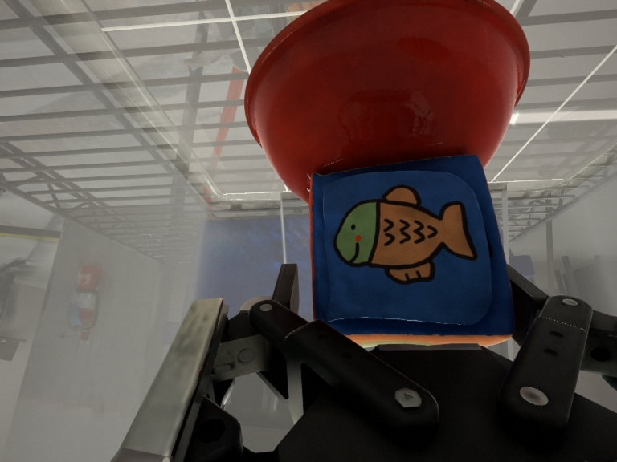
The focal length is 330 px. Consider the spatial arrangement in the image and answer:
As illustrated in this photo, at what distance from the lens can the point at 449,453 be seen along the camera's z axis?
6.3 cm

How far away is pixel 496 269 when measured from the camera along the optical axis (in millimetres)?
128

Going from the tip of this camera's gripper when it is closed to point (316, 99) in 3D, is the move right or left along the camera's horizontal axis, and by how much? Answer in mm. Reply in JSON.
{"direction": "left", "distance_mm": 35}

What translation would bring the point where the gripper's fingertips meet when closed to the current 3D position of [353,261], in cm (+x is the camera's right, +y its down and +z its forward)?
(-2.1, -0.7, -4.1)

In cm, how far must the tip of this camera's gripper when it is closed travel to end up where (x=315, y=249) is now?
4.4

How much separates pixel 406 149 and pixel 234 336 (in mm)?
105

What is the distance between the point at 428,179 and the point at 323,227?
4.9 cm

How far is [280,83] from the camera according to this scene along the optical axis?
15.5 cm

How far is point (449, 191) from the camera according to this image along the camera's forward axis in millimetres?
135

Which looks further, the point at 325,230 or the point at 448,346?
the point at 325,230

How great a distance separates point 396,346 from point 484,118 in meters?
0.112

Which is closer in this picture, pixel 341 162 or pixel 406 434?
pixel 406 434

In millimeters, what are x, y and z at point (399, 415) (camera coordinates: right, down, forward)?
(18, 37, 66)

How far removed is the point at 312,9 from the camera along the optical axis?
0.452 ft

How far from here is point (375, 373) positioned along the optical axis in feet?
0.253

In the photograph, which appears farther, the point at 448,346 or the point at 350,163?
the point at 350,163

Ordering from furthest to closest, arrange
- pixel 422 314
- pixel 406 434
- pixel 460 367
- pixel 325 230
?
pixel 325 230, pixel 422 314, pixel 460 367, pixel 406 434

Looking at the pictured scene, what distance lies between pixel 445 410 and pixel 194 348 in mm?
63

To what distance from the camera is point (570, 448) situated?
0.207 ft

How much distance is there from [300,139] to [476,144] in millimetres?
83

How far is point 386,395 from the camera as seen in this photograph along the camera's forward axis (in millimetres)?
71

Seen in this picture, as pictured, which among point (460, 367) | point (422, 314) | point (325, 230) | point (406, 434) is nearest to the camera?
point (406, 434)

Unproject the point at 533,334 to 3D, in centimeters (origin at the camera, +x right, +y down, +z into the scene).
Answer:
(5.9, 2.7, 8.7)

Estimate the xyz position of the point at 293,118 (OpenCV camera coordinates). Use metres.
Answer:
(-0.007, -0.053, 0.155)

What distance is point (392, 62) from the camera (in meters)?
0.132

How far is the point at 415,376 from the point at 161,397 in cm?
6.0

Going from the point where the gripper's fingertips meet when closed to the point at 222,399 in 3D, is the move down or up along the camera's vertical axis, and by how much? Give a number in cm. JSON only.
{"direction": "down", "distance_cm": 3.5}
